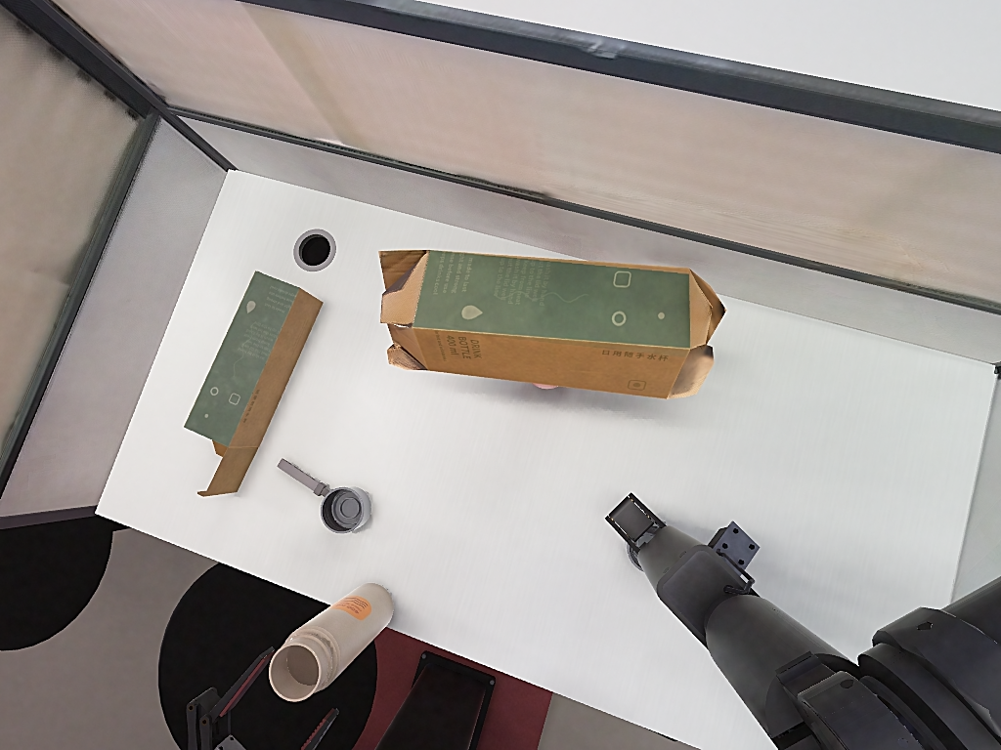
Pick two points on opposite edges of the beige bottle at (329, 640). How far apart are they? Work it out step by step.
True size ≈ 5.8 cm
Endpoints: (309, 620), (351, 662)
Apparent size = √((351 - 309)² + (662 - 620)²) = 59 px
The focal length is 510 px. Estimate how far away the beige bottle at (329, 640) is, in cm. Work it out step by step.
Distance from the camera = focal length · true size / apparent size = 510 · 5.8 / 59 = 50.1 cm
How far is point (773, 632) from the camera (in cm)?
23.3
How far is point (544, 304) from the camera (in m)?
0.396
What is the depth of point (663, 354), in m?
0.390
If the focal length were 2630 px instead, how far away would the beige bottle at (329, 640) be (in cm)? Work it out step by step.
Distance from the camera = focal length · true size / apparent size = 2630 · 5.8 / 59 = 258.5 cm
